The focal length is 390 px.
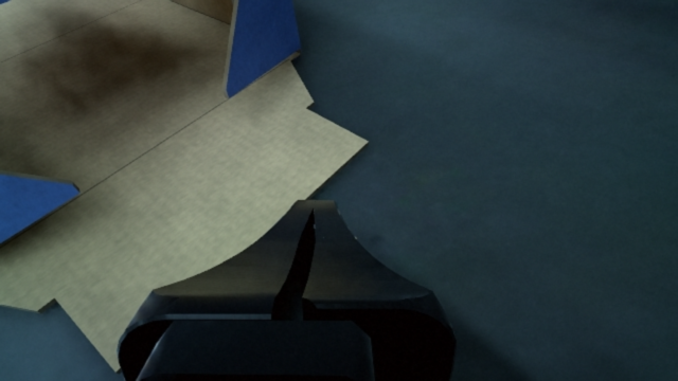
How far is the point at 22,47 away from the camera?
300 mm

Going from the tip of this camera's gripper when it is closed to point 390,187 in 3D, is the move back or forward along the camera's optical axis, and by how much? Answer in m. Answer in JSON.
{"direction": "forward", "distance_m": 0.053}

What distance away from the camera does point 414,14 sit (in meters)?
0.292

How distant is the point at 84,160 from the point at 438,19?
0.247m

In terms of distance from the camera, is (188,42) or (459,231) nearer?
(459,231)

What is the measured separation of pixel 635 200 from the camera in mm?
169

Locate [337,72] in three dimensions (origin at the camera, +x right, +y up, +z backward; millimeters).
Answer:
(-1, 76, -251)

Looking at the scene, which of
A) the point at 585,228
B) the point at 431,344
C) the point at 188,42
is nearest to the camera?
the point at 431,344

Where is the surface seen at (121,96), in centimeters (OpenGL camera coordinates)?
(-13.7, 5.9, -24.6)

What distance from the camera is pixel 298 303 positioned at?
93 mm

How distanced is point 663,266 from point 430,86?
0.142 meters

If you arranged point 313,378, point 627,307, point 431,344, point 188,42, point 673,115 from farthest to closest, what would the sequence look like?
point 188,42, point 673,115, point 627,307, point 431,344, point 313,378

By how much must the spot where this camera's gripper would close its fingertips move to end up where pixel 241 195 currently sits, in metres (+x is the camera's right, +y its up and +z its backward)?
(-0.039, 0.010, -0.053)

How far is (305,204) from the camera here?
12.0cm

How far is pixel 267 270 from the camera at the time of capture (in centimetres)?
7.7

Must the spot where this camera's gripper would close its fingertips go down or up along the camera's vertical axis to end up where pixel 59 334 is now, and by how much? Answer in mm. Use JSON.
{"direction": "down", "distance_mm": 44}

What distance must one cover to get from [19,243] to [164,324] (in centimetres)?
16.8

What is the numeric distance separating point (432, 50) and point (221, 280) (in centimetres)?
23.3

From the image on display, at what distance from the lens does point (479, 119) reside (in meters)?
0.211

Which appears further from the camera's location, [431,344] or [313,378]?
[431,344]

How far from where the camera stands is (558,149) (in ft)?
0.629

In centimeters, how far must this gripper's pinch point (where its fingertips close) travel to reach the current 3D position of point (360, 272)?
5.7

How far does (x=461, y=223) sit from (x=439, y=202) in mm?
14

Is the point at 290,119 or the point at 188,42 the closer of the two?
the point at 290,119

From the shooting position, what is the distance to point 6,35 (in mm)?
316

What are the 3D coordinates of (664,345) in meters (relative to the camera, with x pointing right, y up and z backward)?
(0.109, -0.052, -0.131)

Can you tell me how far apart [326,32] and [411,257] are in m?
0.194
